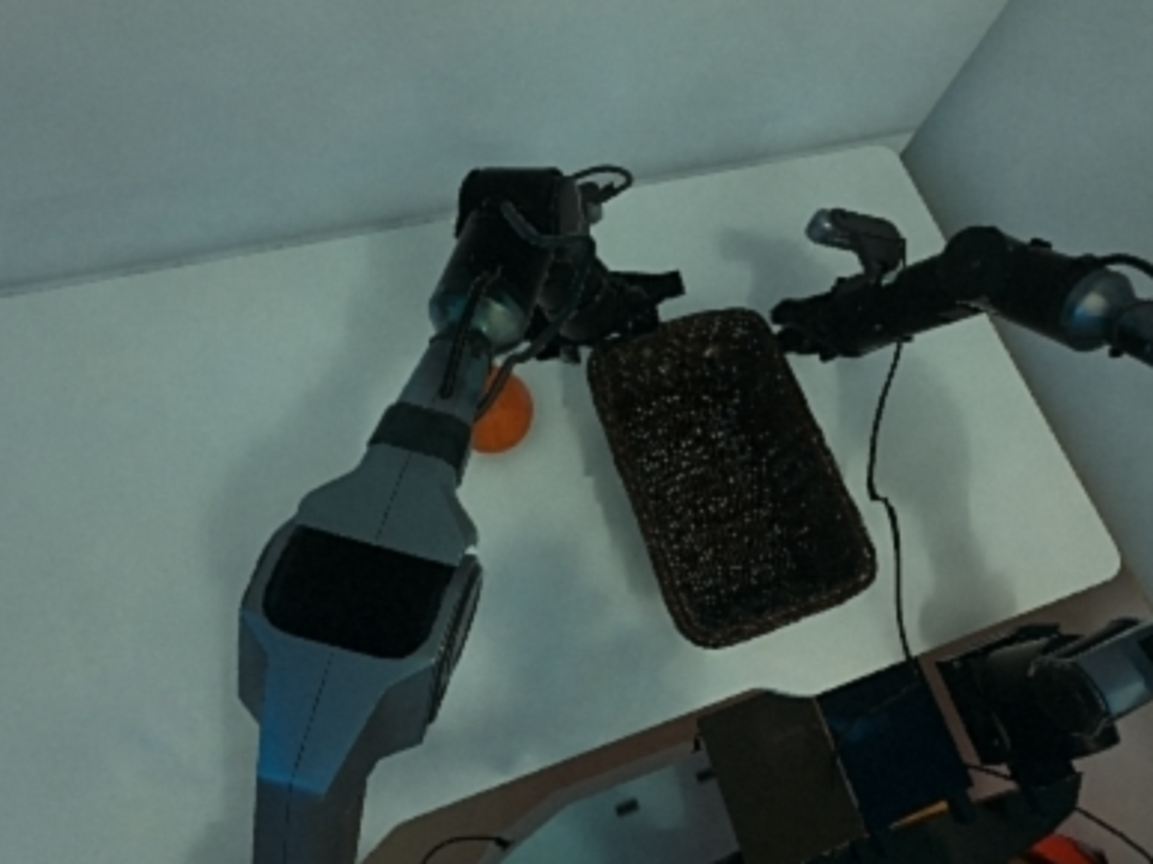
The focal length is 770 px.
How far from the camera would you say the dark brown woven basket seen at column 850, row 546 is? Round it.
Answer:
I'd estimate 71 centimeters.
Tell me the actual length of the dark brown woven basket seen at column 850, row 546. Round it.
Answer:
Roughly 30 centimeters.
